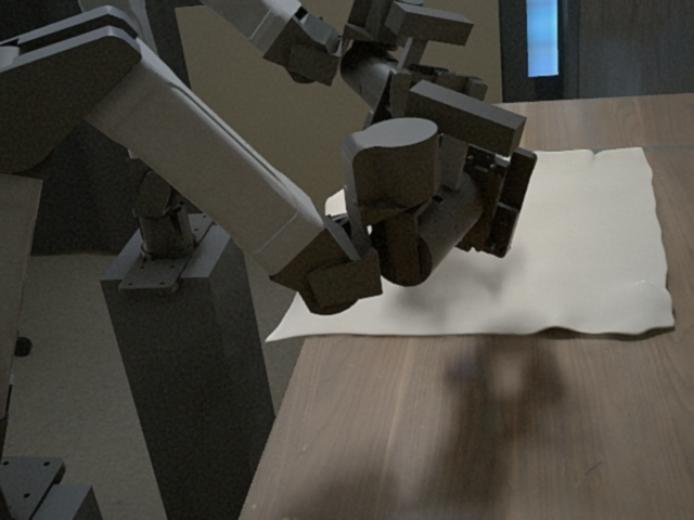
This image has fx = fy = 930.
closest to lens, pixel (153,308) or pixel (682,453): pixel (682,453)
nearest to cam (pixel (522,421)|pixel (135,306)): pixel (522,421)
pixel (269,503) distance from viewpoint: 75.7cm
